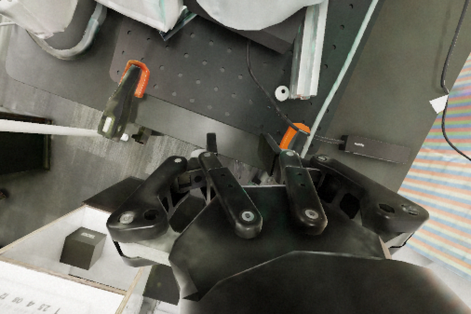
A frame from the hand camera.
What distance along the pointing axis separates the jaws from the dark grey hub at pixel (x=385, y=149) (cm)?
6.8 centimetres
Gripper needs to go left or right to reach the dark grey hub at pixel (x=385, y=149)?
right
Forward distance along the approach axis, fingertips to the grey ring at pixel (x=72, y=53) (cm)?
14.3 centimetres
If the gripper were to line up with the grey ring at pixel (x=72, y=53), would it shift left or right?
left
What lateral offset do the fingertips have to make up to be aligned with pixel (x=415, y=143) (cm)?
right by 28.5 centimetres
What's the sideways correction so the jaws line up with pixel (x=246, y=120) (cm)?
right by 3.0 centimetres
